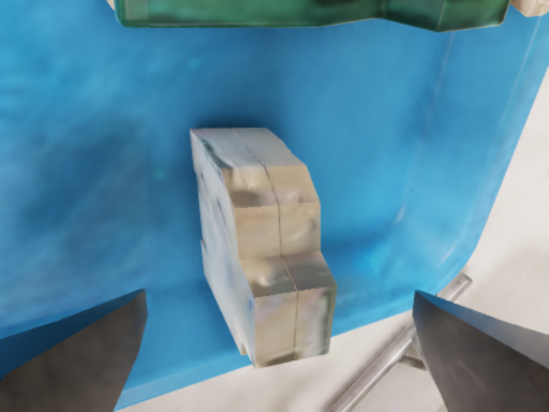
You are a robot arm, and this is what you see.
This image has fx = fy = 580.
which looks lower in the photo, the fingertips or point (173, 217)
The fingertips.
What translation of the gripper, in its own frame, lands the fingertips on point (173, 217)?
Left by 0.038 metres / up by 0.011 metres / forward by 0.035 metres.
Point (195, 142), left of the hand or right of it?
Left.
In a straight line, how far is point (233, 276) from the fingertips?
0.016 metres.
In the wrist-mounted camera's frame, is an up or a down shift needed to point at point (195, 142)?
Up.
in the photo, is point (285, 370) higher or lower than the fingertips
Lower.
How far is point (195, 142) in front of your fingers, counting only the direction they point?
0.024 metres.
